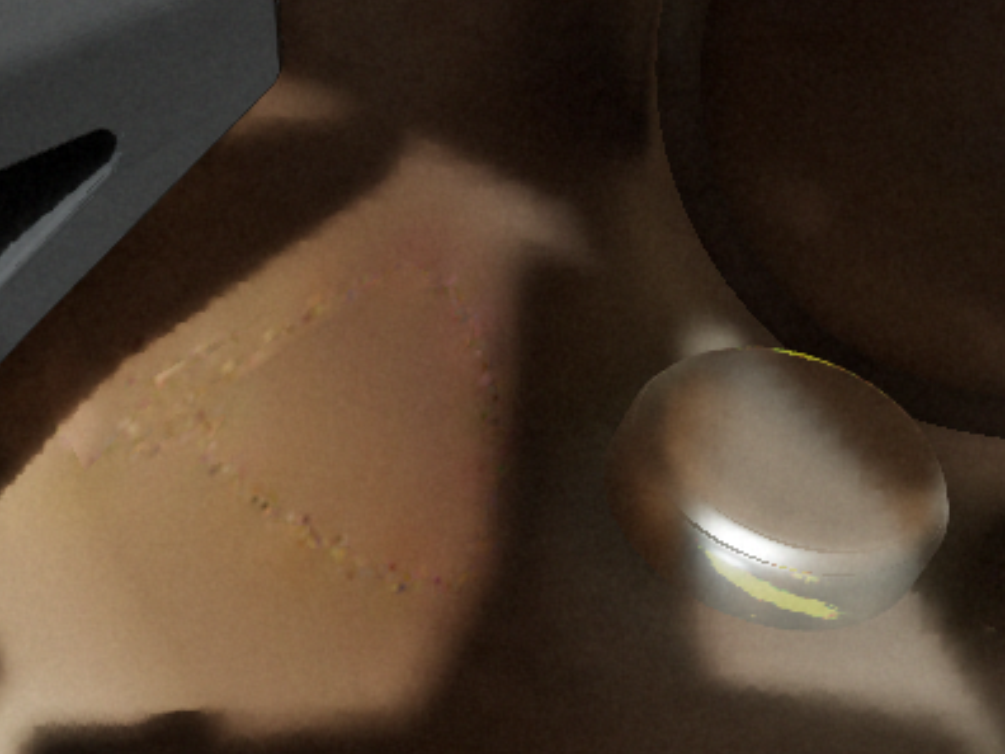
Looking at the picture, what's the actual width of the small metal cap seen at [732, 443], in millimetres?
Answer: 44 mm
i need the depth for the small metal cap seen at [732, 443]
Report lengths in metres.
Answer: 0.156 m
